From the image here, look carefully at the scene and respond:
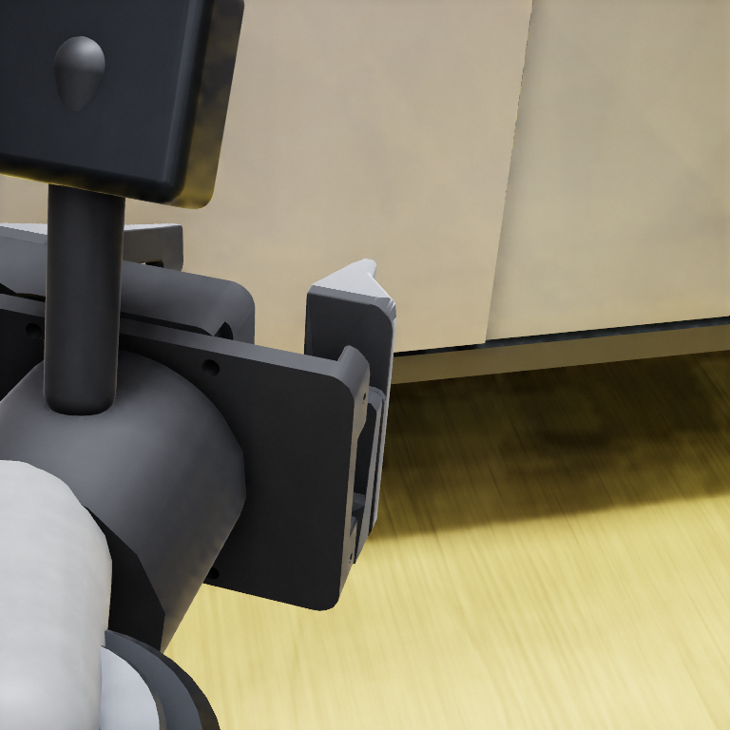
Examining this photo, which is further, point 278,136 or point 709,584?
point 709,584

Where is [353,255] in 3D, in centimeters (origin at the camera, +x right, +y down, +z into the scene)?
(-0.5, -4.2, 43.4)

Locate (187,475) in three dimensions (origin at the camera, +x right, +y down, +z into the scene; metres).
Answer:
(-0.035, 0.022, 0.225)

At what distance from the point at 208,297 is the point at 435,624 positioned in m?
0.315

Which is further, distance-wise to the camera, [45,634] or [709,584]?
[709,584]

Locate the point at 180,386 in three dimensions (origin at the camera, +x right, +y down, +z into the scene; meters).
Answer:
(-0.038, 0.004, 0.237)

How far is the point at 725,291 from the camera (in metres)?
0.490

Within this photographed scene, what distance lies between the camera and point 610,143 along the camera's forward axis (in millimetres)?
428

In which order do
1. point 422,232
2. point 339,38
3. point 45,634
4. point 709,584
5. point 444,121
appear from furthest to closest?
point 709,584 → point 422,232 → point 444,121 → point 339,38 → point 45,634

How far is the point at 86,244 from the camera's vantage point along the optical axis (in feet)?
0.676

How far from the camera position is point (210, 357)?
0.235 m

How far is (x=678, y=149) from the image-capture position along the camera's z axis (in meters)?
0.436

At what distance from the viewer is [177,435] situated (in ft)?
0.747

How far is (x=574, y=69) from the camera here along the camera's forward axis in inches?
15.94

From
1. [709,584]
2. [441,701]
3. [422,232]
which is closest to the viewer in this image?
[422,232]

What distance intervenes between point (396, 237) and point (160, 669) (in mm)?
281

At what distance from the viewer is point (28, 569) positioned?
0.169 metres

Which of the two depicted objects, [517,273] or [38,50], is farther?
[517,273]

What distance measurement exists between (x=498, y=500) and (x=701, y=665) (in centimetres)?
13.0

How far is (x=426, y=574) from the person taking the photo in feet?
1.802

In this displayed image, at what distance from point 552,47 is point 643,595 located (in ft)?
0.897

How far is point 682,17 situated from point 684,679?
0.285 meters

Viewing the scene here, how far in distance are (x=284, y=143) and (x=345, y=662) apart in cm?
23.9
